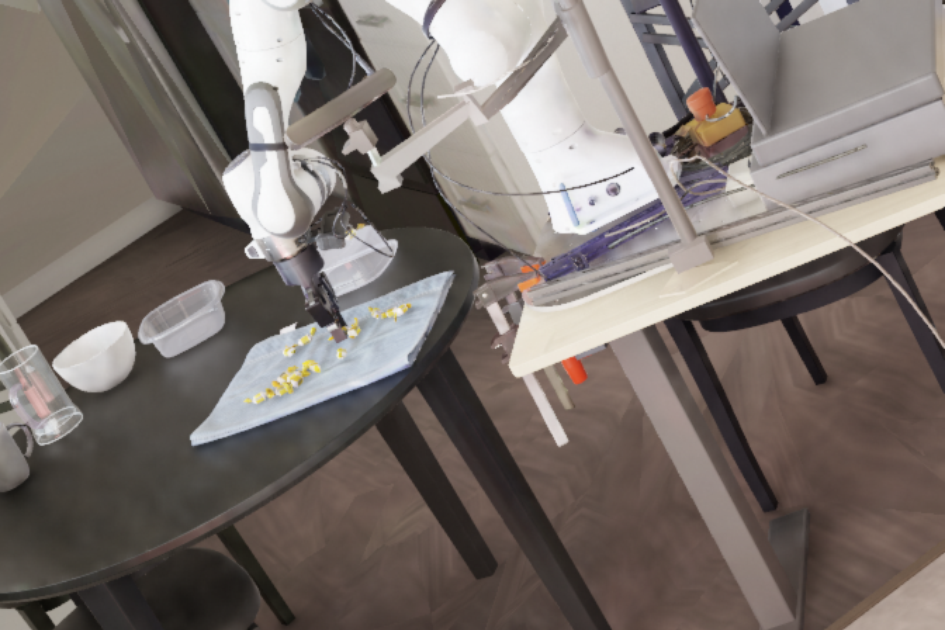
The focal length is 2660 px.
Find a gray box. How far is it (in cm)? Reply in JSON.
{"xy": [831, 80], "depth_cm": 394.8}
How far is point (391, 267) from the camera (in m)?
4.70
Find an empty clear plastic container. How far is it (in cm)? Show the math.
Pixel: (194, 308)
Edge pixels: (144, 344), (220, 300)
Span in pixels = √((220 − 144)² + (344 − 300)²) = 88 px
Physical span ≈ 16.3 cm
Distance = focal length × physical span / span in pixels = 2660 × 16.3 / 88 = 492.7 cm
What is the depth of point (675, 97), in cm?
499.6
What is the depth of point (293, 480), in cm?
412.5
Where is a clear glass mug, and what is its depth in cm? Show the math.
Pixel: (26, 381)
Edge pixels: (10, 354), (64, 435)
Span in pixels = √((64 − 10)² + (435 − 354)²) = 97 px
Physical span ≈ 18.3 cm
Distance = focal length × physical span / span in pixels = 2660 × 18.3 / 97 = 501.8 cm
